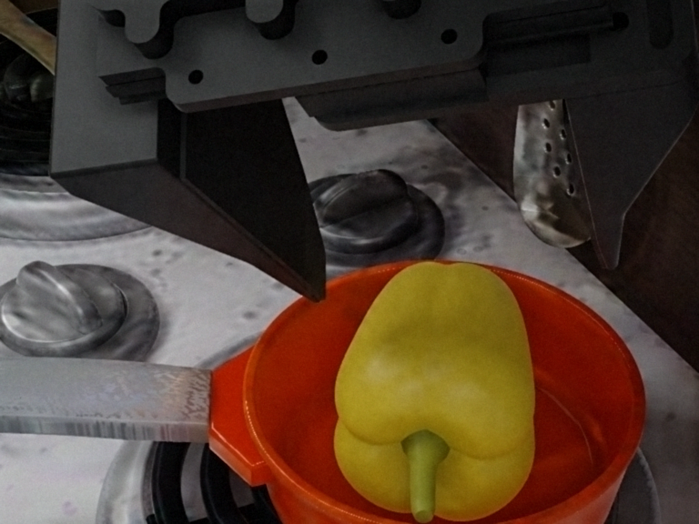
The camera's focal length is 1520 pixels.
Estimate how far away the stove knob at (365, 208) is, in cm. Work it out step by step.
Real span ~ 2.4 cm
Endpoints: (356, 173), (377, 251)
Span in the image = sqrt((377 - 356)**2 + (251 - 173)**2) = 81 px
Distance from the camera = focal length * real span / span in the image = 1520 * 2.4 / 81 = 45.0 cm
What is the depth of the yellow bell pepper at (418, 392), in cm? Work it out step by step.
Real span ~ 4.3 cm
Endpoints: (334, 392), (534, 392)
Span in the image = 534 - 334 = 200 px
Distance from the camera = focal length * real span / span in the image = 1520 * 4.3 / 200 = 32.7 cm
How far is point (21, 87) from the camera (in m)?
0.50
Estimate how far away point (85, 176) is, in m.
0.26
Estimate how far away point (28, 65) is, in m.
0.51
